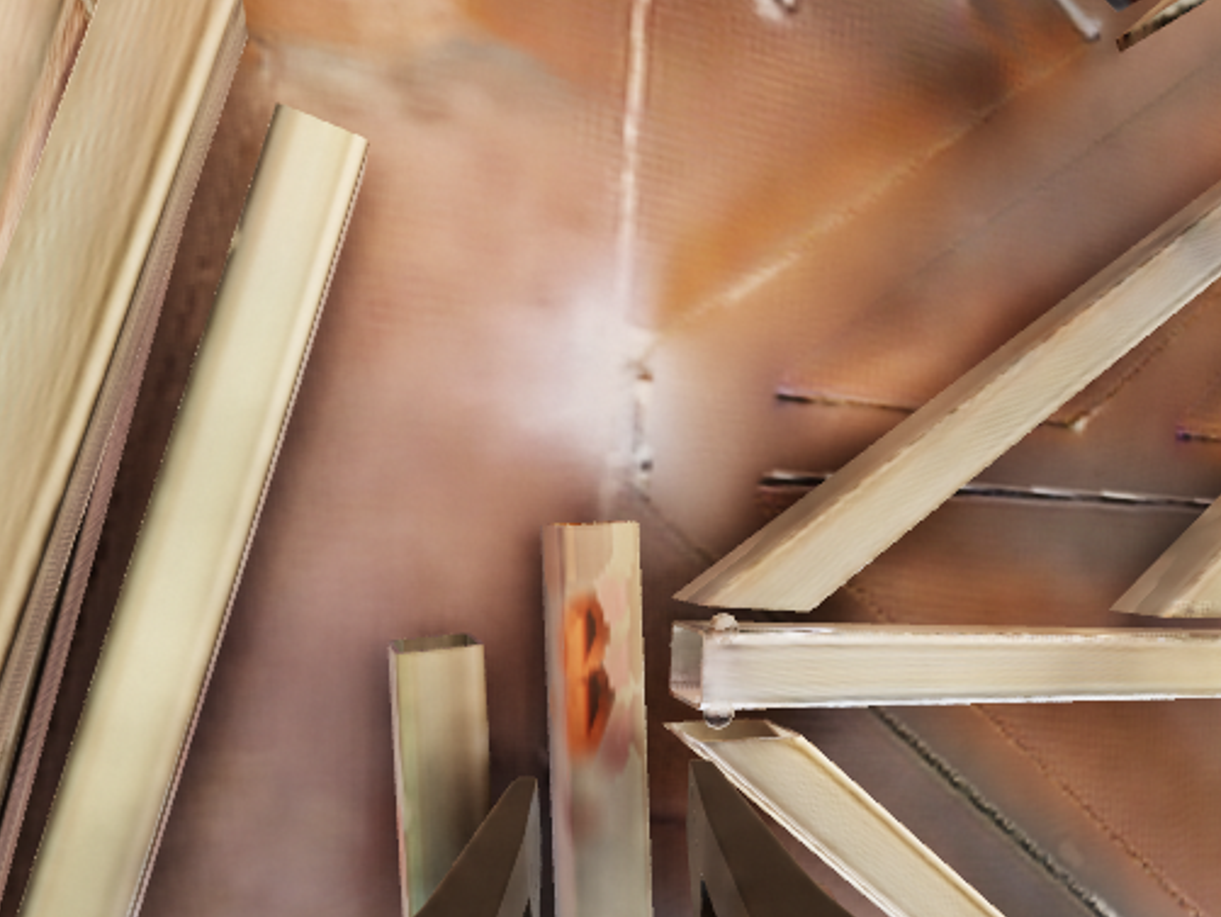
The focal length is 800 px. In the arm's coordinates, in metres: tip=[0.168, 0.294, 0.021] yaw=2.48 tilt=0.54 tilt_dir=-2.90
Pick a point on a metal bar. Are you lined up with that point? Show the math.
Metal bar: pixel (604, 747)
Going straight down, the gripper lands at: (603, 794)
Offset right in the image ≈ 0.000 m
Offset up in the image ≈ 0.006 m
Image right, in the arm's axes = (cos(yaw), sin(yaw)) = (cos(2.48), sin(2.48)) = (-0.789, 0.614)
Image up, in the arm's axes = (-sin(yaw), cos(yaw)) = (-0.614, -0.789)
Move = offset right × image right + offset up × image up = 0.000 × (-0.789, 0.614) + 0.006 × (-0.614, -0.789) = (-0.004, -0.005) m
New position = tip + move = (0.168, 0.294) + (-0.004, -0.005) = (0.164, 0.289) m
Distance to move = √((-0.004)² + (-0.005)²) = 0.006 m
Lined up (within 0.02 m)? 0.006 < 0.02, so yes
